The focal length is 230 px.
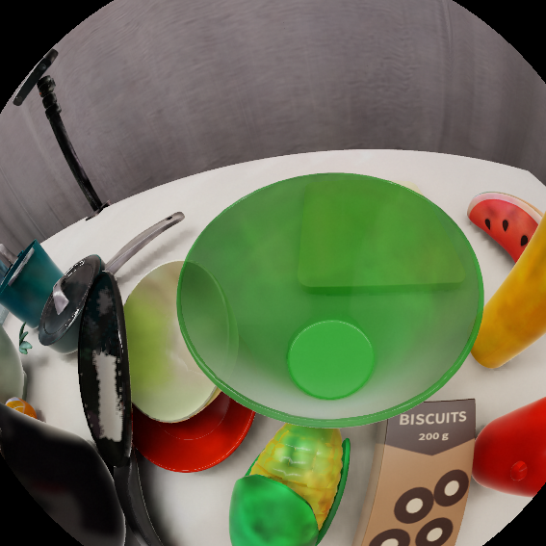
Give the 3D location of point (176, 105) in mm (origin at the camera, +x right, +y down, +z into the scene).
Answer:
(-244, -420, 427)

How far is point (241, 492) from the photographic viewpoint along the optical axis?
0.047m

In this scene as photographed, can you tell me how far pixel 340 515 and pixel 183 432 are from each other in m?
0.091

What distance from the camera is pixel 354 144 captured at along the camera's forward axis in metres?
0.468

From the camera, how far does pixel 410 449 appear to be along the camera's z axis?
5.7 cm

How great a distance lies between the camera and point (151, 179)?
23.65 inches

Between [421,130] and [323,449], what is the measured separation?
66.0 centimetres

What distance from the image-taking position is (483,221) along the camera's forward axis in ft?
0.421

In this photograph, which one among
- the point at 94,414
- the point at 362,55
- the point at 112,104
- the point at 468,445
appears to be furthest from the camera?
the point at 112,104

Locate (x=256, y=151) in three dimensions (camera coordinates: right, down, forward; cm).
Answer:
(-4.5, -32.0, 54.1)

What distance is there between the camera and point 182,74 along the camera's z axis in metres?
0.359

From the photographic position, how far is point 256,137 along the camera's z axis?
0.509m

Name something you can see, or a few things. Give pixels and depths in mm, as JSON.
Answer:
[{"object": "green cup", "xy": [384, 315], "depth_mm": 95}, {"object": "black frying pan", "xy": [109, 393], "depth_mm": 90}, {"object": "cookware", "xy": [50, 327], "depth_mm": 144}, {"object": "toy corn", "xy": [304, 467], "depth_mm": 52}, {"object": "small toy food box", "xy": [422, 454], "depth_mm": 54}]

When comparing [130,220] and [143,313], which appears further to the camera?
[130,220]

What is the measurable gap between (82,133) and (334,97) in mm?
756

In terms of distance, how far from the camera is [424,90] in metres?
0.330

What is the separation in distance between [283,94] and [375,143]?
251 millimetres

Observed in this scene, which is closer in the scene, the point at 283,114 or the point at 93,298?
the point at 93,298
